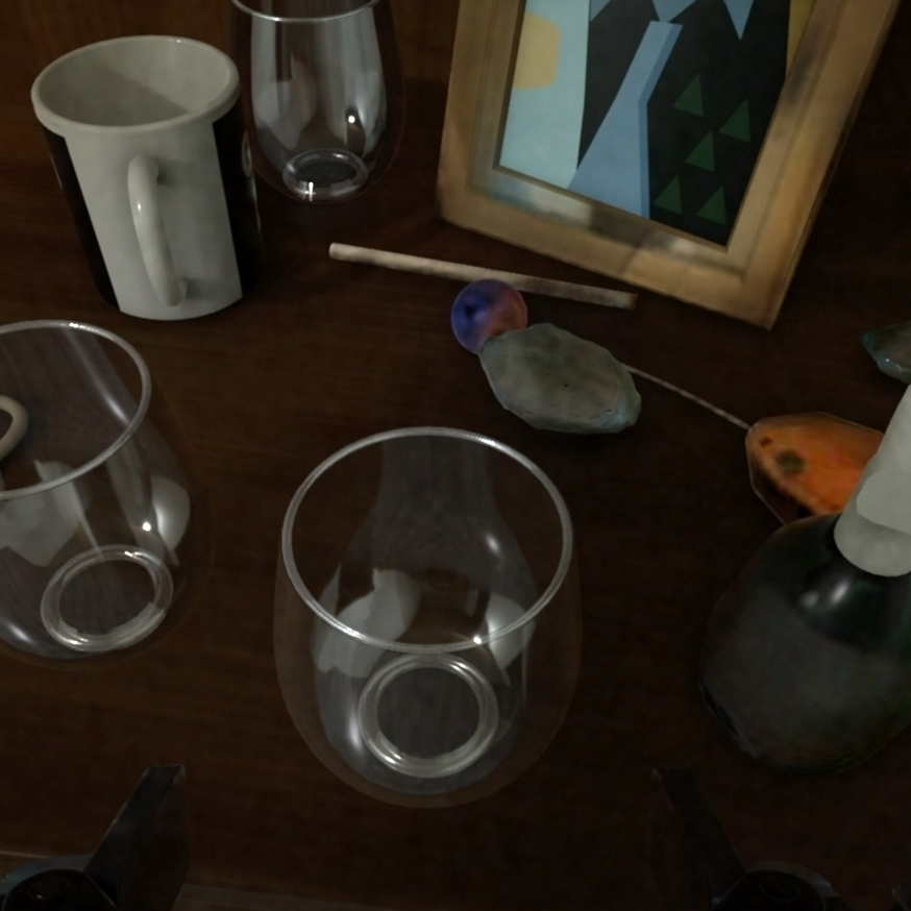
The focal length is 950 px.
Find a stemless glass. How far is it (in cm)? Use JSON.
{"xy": [376, 640], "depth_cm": 20.6}
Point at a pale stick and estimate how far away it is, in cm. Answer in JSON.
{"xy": [440, 269], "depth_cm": 43.8}
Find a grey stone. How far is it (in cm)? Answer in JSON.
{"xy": [567, 364], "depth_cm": 33.7}
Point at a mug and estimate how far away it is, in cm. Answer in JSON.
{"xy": [124, 139], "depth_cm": 35.2}
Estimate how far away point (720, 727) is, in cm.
29.4
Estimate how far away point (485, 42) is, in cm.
41.7
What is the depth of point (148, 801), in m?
0.157
